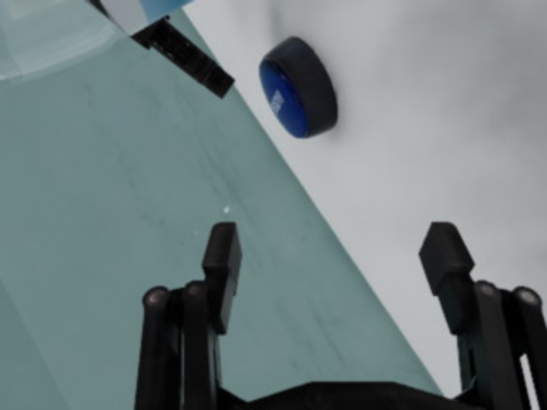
[request] Need depth of the spot at pixel x=63, y=111 from the camera. (Unit: centimetres) Round it. Digits only.
[reply] 53
[request] Tell me if the spot at pixel x=435, y=318 is beyond 70cm from the camera.
[reply] nope
[request] What's the distance from my viewpoint to the spot at pixel x=334, y=407? (Unit: centimetres) Round it. Digits only.
[reply] 6
[request] what is distance of the spot at pixel x=118, y=349 to the camera
(Unit: centimetres) Round it. Digits only.
[reply] 46
[request] Who's farther from the camera here, the spot at pixel x=208, y=353 or the spot at pixel x=385, y=39?
[reply] spot at pixel x=385, y=39
[request] Can you tell how far the spot at pixel x=197, y=214 is from the camera? (Unit: centimetres) Round it. Digits only.
[reply] 50
